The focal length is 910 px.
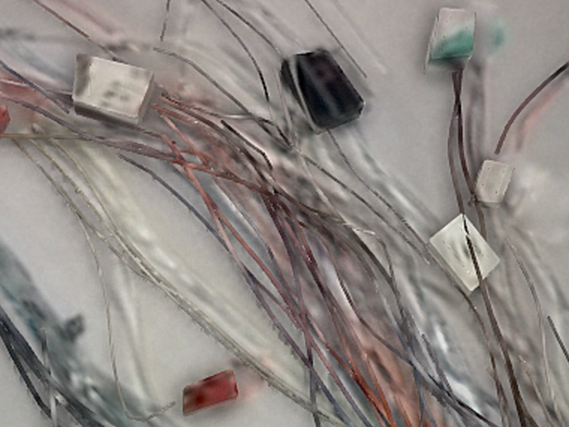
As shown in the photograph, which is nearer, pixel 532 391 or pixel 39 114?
pixel 532 391

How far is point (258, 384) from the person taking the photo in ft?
1.122

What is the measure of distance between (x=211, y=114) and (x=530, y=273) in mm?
149

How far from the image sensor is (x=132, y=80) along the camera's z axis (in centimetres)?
37.8

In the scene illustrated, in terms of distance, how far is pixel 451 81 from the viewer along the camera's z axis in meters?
0.411

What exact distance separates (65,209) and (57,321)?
4.6 centimetres

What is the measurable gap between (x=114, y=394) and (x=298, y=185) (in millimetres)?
113

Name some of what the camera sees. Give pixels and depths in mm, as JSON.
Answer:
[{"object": "black connector", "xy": [330, 104], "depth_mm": 384}, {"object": "loose white connector", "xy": [455, 252], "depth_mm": 365}]

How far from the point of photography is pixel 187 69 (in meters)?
0.397

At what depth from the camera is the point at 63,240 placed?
0.358m

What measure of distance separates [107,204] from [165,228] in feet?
0.081

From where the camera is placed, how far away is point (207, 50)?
1.321ft

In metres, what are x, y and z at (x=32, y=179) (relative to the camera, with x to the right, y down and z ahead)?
(-0.099, -0.013, 0.367)

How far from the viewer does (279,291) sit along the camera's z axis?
0.353 m

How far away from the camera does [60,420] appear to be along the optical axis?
12.74 inches

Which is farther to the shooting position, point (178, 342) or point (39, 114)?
point (39, 114)

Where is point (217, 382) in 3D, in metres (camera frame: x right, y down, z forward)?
(-0.024, 0.062, 0.332)
